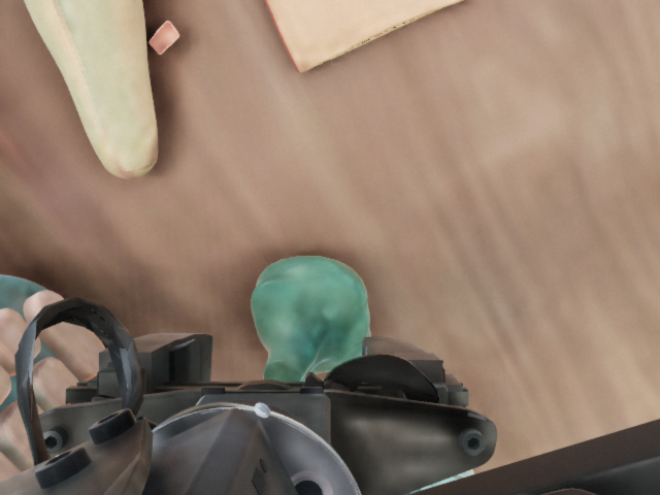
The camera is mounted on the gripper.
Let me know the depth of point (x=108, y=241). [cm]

Approx. 23.3 centimetres.

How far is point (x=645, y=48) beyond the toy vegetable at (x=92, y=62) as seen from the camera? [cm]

Approx. 3.4 centimetres.

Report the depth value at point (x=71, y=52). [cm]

Approx. 18.2 centimetres.

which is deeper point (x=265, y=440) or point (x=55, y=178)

Point (x=55, y=178).

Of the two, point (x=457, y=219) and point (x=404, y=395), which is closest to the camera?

Point (x=404, y=395).

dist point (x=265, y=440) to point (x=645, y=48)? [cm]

Approx. 20.4 centimetres.

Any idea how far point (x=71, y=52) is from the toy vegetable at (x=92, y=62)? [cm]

Approx. 0.6 centimetres.

